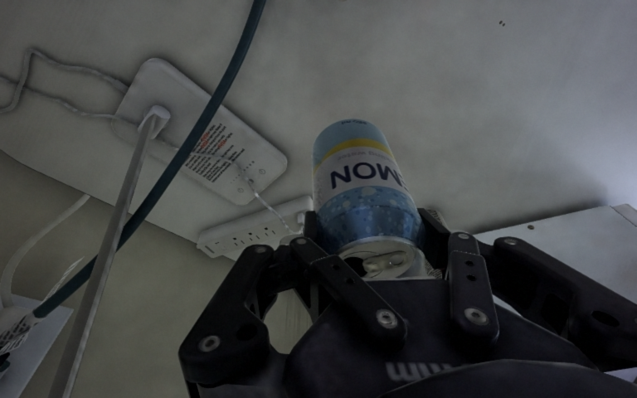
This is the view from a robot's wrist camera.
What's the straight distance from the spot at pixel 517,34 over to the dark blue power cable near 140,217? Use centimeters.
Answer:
Looks like 39.5 cm.
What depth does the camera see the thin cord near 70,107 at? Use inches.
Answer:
The camera is 10.9 in from the thin cord near 70,107.
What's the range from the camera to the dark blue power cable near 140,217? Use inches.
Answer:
The camera is 8.4 in from the dark blue power cable near 140,217.
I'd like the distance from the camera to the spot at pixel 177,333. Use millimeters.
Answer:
It's roughly 370 mm from the lens.
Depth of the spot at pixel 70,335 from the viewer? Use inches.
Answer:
About 5.7 in from the camera.
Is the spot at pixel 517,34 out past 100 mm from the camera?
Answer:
Yep.
